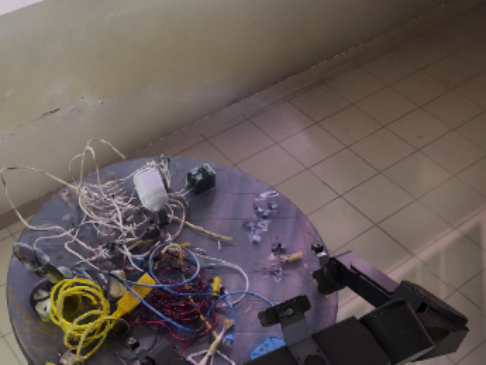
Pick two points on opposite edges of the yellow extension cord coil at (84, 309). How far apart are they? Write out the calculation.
True span ≈ 16.0 cm
Endpoints: (62, 329), (106, 290)
Span in the image = √((106 - 62)² + (329 - 290)²) = 59 px
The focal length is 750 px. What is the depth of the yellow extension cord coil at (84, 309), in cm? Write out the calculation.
Distance = focal length × true span / span in the image = 750 × 16.0 / 59 = 203.4 cm
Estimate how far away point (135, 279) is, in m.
2.113
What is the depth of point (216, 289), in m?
2.093
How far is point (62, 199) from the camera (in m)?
2.378
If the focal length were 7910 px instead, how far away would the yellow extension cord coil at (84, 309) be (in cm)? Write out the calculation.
Distance = focal length × true span / span in the image = 7910 × 16.0 / 59 = 2145.1 cm
